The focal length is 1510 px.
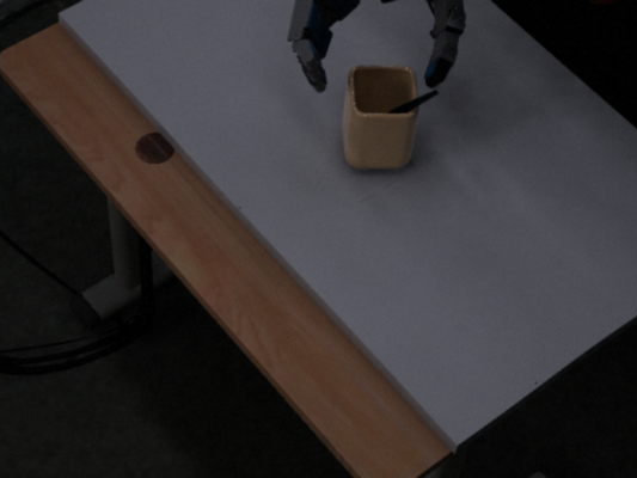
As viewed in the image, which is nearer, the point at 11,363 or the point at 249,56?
the point at 249,56

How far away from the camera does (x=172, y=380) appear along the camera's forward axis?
245.3 centimetres

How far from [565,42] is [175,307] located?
2.559ft

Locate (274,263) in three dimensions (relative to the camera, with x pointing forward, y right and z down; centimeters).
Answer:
(181.5, -5.3, 3.0)

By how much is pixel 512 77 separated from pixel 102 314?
0.862 meters

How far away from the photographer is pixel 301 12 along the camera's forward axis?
173.1cm

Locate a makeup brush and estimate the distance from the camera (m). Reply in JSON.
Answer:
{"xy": [415, 102], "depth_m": 1.774}

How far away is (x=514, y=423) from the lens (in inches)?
96.10

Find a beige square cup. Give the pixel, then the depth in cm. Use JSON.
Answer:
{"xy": [374, 133], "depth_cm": 180.6}

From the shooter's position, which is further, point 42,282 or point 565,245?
point 42,282

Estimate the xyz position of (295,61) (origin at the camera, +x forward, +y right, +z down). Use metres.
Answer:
(1.973, -0.030, -0.233)

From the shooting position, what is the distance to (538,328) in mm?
1759

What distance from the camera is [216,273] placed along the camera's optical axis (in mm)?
1803

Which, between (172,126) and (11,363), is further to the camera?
(11,363)

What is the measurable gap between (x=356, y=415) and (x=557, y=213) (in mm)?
374

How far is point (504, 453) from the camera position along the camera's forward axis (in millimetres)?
2410

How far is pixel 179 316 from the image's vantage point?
99.32 inches

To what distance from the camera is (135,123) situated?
1.926m

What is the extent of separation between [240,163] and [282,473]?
2.234 ft
